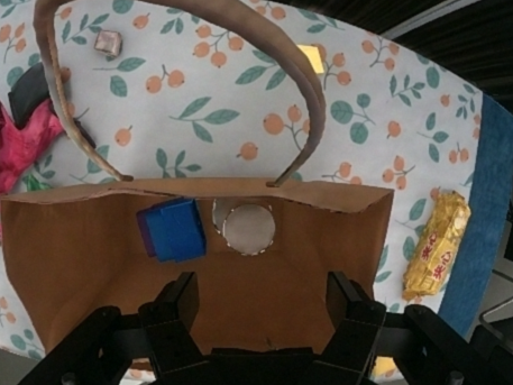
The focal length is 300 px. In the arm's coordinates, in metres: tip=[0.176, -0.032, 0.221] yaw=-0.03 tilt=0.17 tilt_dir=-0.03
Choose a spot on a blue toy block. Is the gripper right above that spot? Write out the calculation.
Blue toy block: at (180, 227)
Spot straight below the gripper: (237, 227)
Gap right in the image ≈ -0.059 m
Gap up in the image ≈ -0.005 m
Image right, in the arm's axes = (cos(yaw), sin(yaw)) = (cos(-0.03), sin(-0.03)) = (1.000, -0.030)
Image up, in the arm's axes = (-sin(yaw), cos(yaw)) = (0.030, 1.000)
Move = gap right × image right + gap up × image up = -0.059 × (1.000, -0.030) + (-0.005) × (0.030, 1.000) = (-0.059, -0.003) m
Goal = tip + move = (0.176, -0.032) + (-0.059, -0.003) = (0.117, -0.035) m
Length of the move = √((-0.059)² + (-0.003)²) = 0.059 m
Lined up (within 0.02 m)? 0.059 ≥ 0.02, so no
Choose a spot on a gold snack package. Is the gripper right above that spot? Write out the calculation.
Gold snack package: at (432, 244)
Spot straight below the gripper: (237, 227)
Gap right in the image ≈ 0.306 m
Gap up in the image ≈ -0.054 m
Image right, in the arm's axes = (cos(yaw), sin(yaw)) = (cos(-0.03), sin(-0.03)) = (1.000, -0.030)
Image up, in the arm's axes = (-sin(yaw), cos(yaw)) = (0.030, 1.000)
Move = gap right × image right + gap up × image up = 0.306 × (1.000, -0.030) + (-0.054) × (0.030, 1.000) = (0.304, -0.063) m
Goal = tip + move = (0.176, -0.032) + (0.304, -0.063) = (0.480, -0.095) m
Length of the move = √(0.304² + (-0.063)²) = 0.310 m
Lined up (within 0.02 m)? 0.310 ≥ 0.02, so no
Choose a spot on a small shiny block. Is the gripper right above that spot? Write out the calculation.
Small shiny block: at (111, 38)
Spot straight below the gripper: (237, 227)
Gap right in the image ≈ -0.154 m
Gap up in the image ≈ 0.233 m
Image right, in the arm's axes = (cos(yaw), sin(yaw)) = (cos(-0.03), sin(-0.03)) = (1.000, -0.030)
Image up, in the arm's axes = (-sin(yaw), cos(yaw)) = (0.030, 1.000)
Move = gap right × image right + gap up × image up = -0.154 × (1.000, -0.030) + 0.233 × (0.030, 1.000) = (-0.147, 0.238) m
Goal = tip + move = (0.176, -0.032) + (-0.147, 0.238) = (0.029, 0.206) m
Length of the move = √((-0.147)² + 0.238²) = 0.280 m
Lined up (within 0.02 m)? 0.280 ≥ 0.02, so no
